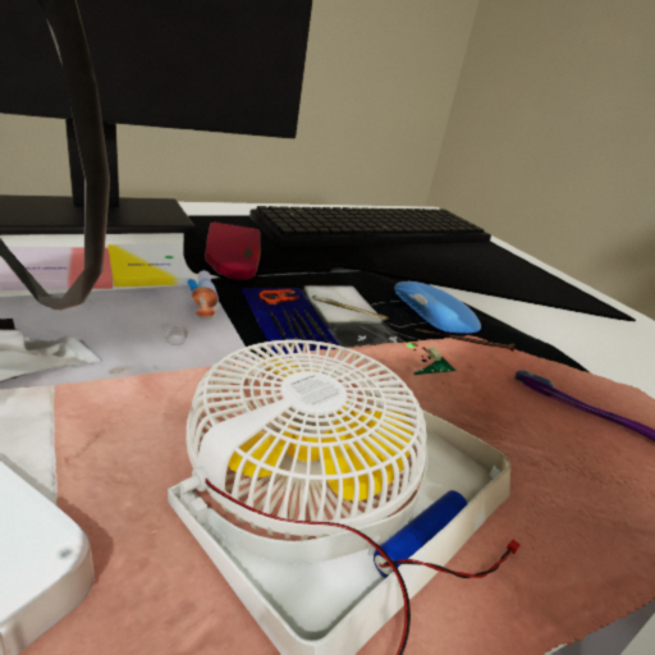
Can you tell how far the keyboard at [417, 221] is from the camera? No need to be exact. Say it as you would aloud.
eighty-five centimetres
distance camera the dark red case at [237, 262]
No need to be exact. Say it as you would aloud.
sixty centimetres
Estimate the true distance between the dark red case at [237, 262] and the black desk mat at [458, 262]. No need to be exact. Say it as you would aloud.
thirty-six centimetres
In this picture, how far from the camera is the white fan at [289, 450]? No need to be exact. Say it as you would aloud.
thirty-three centimetres
